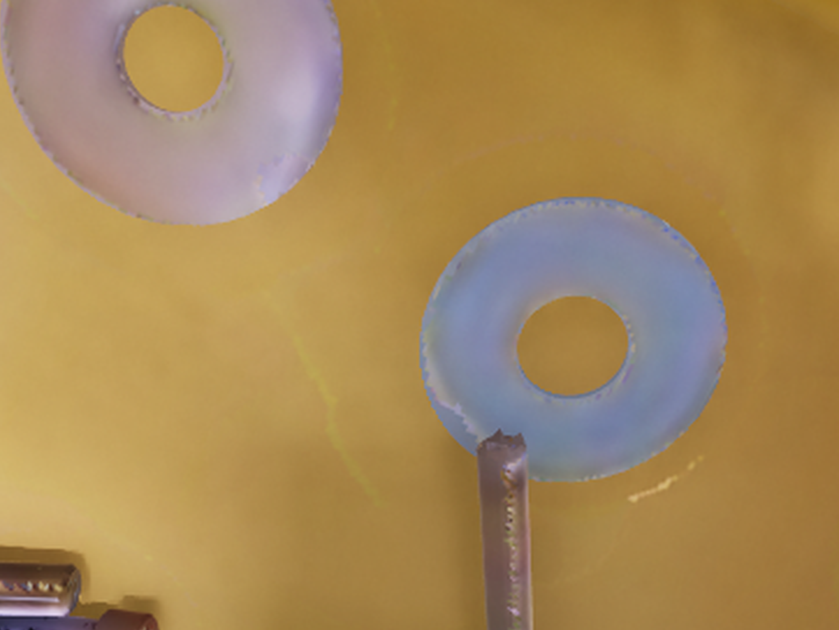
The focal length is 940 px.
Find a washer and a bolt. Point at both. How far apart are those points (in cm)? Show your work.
Washer: at (186, 170), depth ≈ 9.6 cm
Bolt: at (504, 526), depth ≈ 10.4 cm
Gap across the image ≈ 4.9 cm
Depth gap = 10.4 - 9.6 = 0.8 cm
Straight-line distance = √(gap across the image² + depth gap²) = √(4.9² + 0.8²) = 5.0 cm
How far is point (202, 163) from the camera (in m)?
0.096
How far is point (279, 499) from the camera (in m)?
0.112
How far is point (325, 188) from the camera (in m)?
0.099
